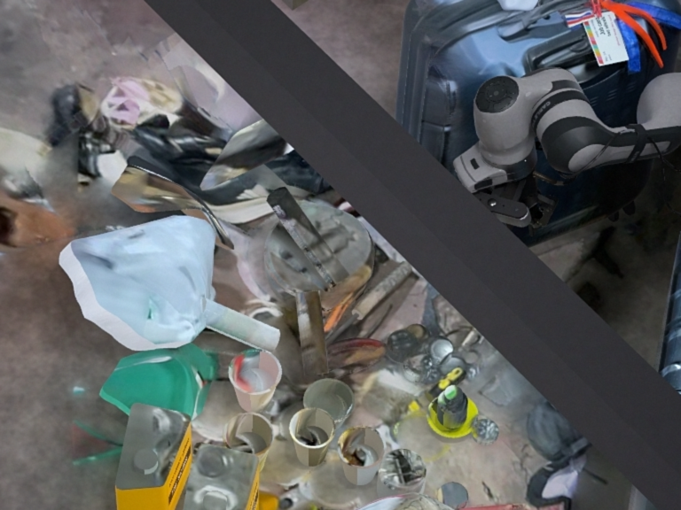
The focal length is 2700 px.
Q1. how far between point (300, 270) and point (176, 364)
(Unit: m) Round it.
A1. 0.3 metres.

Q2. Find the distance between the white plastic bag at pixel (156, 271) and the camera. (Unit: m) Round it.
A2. 4.7 metres.

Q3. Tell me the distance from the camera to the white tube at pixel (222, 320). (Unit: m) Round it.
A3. 4.7 metres.

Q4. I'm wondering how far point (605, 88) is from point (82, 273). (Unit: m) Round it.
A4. 1.0 metres.

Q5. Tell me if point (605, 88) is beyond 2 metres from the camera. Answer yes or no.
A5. Yes.

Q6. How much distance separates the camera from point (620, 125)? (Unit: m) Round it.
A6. 4.6 metres.

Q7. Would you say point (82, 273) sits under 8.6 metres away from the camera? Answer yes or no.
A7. Yes.

